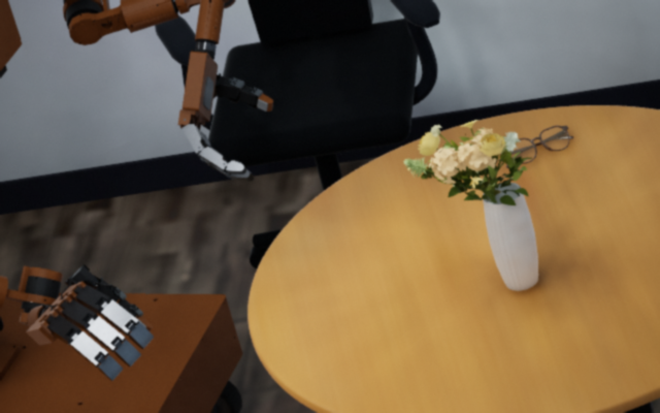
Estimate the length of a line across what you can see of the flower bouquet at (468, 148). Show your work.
Actual size ≈ 12.4 cm
Edge pixels: (464, 193), (472, 120)
Apparent size = √((472 − 464)² + (193 − 120)²) = 73 px
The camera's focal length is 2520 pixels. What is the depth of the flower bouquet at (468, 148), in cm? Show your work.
Distance = focal length × actual size ÷ apparent size = 2520 × 12.4 ÷ 73 = 428.1 cm
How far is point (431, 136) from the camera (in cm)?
433.6
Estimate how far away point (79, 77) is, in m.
6.342
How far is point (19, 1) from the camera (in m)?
6.236
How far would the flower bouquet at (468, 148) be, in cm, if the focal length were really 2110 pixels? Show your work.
Distance = focal length × actual size ÷ apparent size = 2110 × 12.4 ÷ 73 = 358.4 cm
